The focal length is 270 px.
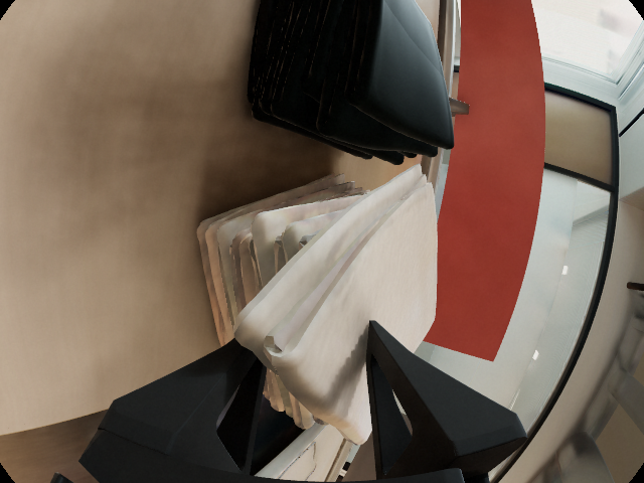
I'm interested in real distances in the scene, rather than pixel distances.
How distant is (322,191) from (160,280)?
0.146 m

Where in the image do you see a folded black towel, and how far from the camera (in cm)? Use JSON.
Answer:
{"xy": [397, 45], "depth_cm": 14.7}

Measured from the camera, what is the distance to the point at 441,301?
0.748m

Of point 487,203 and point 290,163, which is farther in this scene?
point 487,203

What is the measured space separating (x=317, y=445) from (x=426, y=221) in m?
0.618

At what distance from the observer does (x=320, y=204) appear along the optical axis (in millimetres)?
144

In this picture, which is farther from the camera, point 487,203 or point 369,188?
point 487,203

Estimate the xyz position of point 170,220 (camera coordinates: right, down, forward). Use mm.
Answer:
(-88, -12, 139)

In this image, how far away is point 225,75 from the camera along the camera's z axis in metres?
0.141

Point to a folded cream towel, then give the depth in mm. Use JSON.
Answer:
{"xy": [296, 311], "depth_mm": 72}

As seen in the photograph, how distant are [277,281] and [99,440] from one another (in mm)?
59

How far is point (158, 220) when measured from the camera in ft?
0.433

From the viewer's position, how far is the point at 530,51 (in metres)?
0.565

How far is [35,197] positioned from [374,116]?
0.620 ft

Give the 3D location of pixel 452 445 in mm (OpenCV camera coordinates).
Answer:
(23, 36, 34)

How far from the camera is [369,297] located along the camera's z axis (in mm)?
107

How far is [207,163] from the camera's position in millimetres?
152

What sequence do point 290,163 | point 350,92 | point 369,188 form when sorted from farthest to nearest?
point 369,188 > point 290,163 > point 350,92

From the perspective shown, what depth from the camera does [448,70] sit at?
69.5cm
